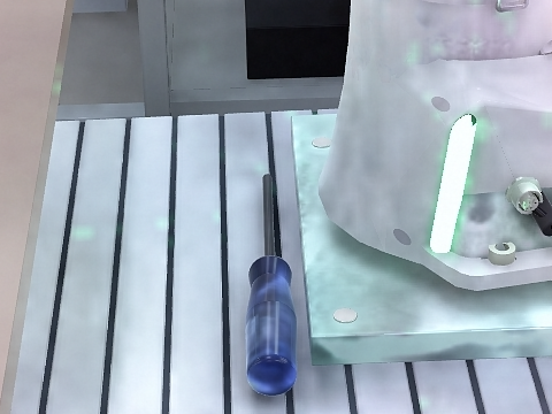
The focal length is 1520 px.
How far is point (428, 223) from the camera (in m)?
0.748
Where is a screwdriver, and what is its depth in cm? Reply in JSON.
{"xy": [274, 284], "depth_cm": 77.4}
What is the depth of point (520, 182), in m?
0.736
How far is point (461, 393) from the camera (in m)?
0.729
